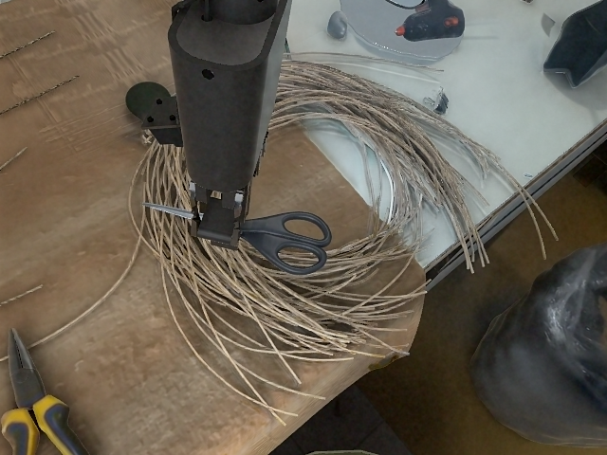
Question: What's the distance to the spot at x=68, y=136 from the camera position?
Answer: Depth: 493 millimeters.

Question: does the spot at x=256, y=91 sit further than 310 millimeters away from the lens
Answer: no

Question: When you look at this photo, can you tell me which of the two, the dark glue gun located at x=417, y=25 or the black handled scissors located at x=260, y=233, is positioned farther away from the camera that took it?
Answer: the dark glue gun

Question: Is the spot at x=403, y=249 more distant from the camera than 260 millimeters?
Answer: yes

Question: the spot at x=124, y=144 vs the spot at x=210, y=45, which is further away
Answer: The spot at x=124, y=144 is more distant.

